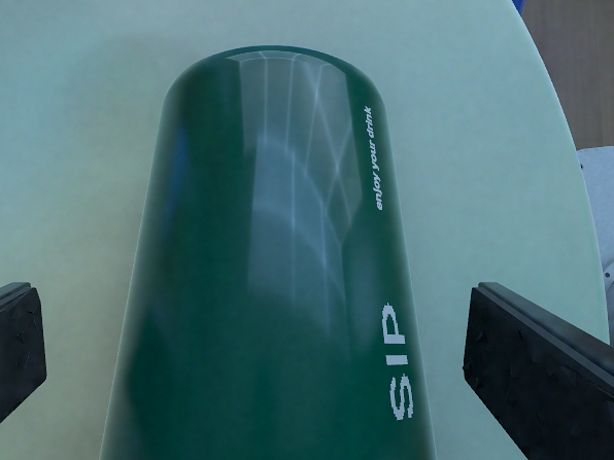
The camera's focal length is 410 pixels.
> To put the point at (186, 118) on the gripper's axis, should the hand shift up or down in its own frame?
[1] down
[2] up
2
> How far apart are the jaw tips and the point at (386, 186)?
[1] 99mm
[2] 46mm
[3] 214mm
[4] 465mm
2
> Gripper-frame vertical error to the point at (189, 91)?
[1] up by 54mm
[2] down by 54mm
1
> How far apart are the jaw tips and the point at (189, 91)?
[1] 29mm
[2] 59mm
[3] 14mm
2
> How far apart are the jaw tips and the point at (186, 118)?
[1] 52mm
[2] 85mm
1
